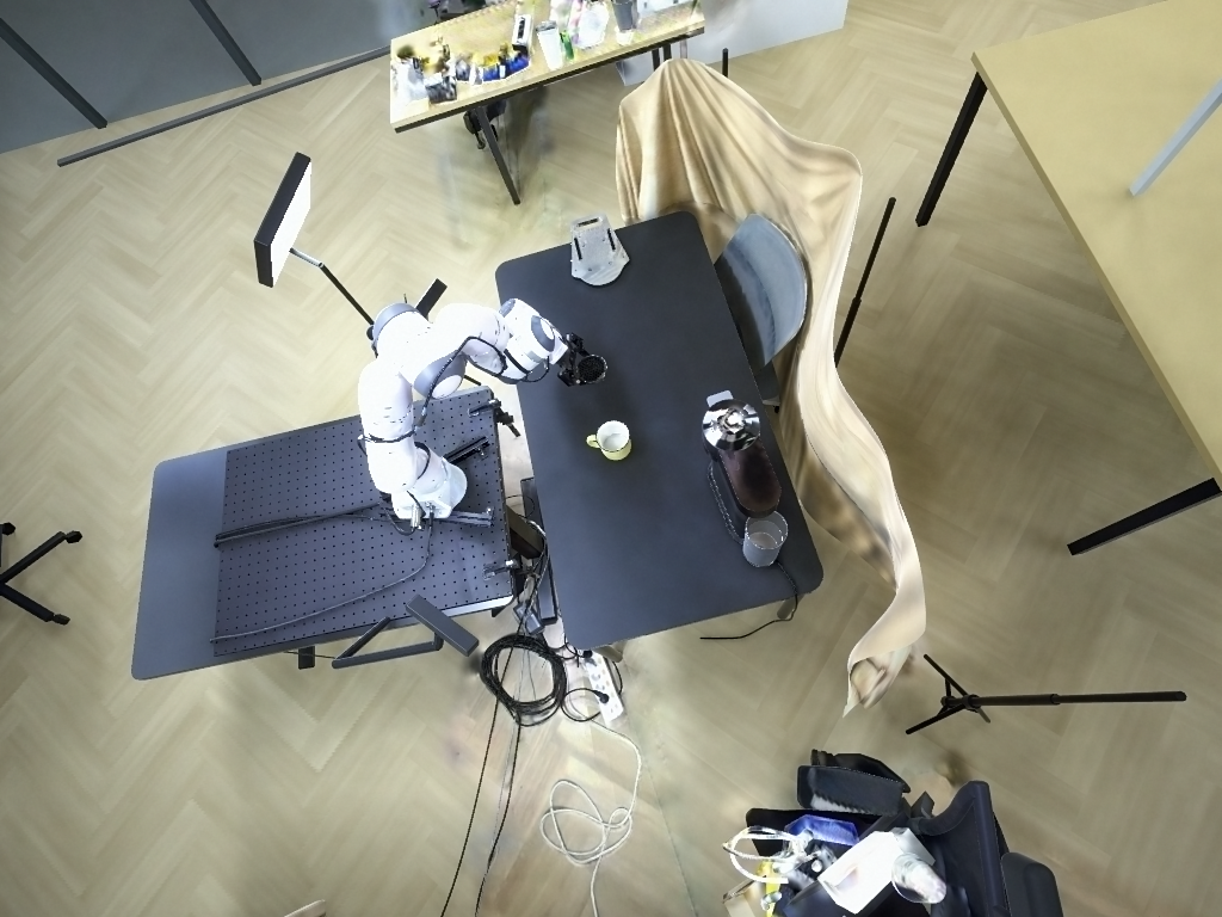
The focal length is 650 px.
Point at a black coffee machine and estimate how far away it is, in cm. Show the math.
Pixel: (734, 420)
Opposite edges: (717, 394), (755, 517)
Size in pixels = sqrt((755 - 717)**2 + (517 - 394)**2) = 129 px
Actual size ~ 31.4 cm
Distance from the camera = focal length * actual size / size in pixels = 650 * 31.4 / 129 = 158.2 cm
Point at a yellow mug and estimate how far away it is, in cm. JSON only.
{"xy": [613, 443], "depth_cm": 187.6}
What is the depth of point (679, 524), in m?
1.774
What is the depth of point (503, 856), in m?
2.205
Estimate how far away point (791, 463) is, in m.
2.505
